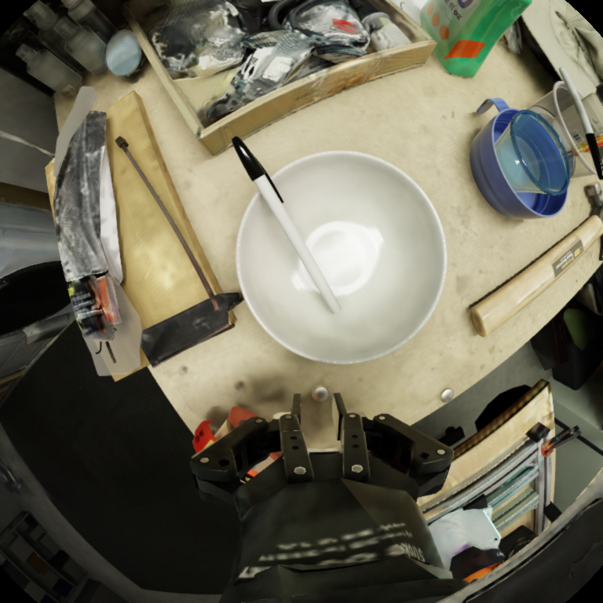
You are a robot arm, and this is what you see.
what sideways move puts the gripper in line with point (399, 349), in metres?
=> right: 0.074
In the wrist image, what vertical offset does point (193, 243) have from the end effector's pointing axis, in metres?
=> up: 0.127
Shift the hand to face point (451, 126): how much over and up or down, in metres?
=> right: 0.136 / up: 0.252
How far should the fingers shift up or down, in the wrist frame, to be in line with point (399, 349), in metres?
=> up: 0.036
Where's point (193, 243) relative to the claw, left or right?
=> left
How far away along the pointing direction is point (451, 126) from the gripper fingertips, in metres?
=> 0.023
